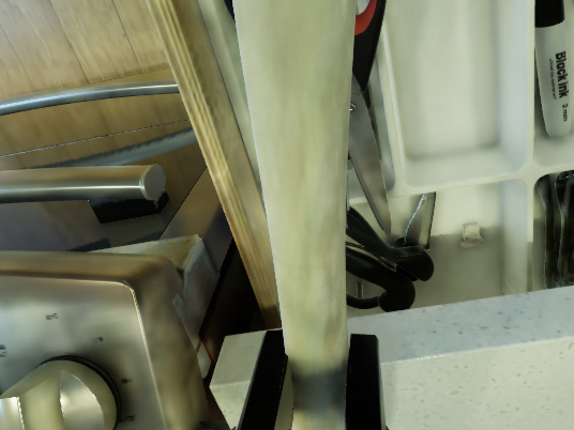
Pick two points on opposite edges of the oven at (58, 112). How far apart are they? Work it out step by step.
True size ≈ 8.0 cm
Endpoints: (54, 88), (65, 144)
Size in the image = √((65 − 54)² + (144 − 88)²) = 57 px
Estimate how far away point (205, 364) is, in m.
0.28
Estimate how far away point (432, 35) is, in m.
0.31
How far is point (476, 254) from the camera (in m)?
0.39
